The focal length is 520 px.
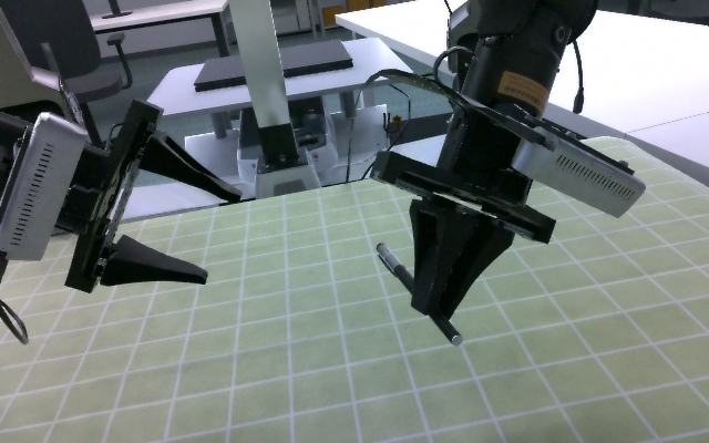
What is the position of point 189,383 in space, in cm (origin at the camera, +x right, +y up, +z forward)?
(-13.6, -13.5, 43.5)

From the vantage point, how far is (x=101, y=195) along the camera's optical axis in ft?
1.136

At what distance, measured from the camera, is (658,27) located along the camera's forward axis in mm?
1297

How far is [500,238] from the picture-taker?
13.41 inches

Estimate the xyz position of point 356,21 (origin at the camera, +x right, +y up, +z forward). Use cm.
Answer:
(0.6, 74.7, 195.6)

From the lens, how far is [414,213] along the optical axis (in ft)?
1.183

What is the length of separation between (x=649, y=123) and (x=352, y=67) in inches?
21.62

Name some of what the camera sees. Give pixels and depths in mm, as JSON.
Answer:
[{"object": "black pen", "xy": [435, 318], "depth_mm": 343}, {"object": "laptop computer", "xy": [328, 62], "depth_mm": 1048}]

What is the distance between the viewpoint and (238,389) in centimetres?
42.2

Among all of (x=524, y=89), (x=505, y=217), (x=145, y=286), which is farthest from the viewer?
(x=145, y=286)

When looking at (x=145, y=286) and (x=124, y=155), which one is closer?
(x=124, y=155)

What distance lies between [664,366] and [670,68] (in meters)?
0.824

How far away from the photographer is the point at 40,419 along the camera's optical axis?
42.1 centimetres

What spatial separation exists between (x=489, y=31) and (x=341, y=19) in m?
1.877

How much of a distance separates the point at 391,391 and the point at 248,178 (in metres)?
0.613

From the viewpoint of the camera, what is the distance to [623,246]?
52.4 centimetres

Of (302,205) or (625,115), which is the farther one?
(625,115)

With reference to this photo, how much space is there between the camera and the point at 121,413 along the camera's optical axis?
415 millimetres
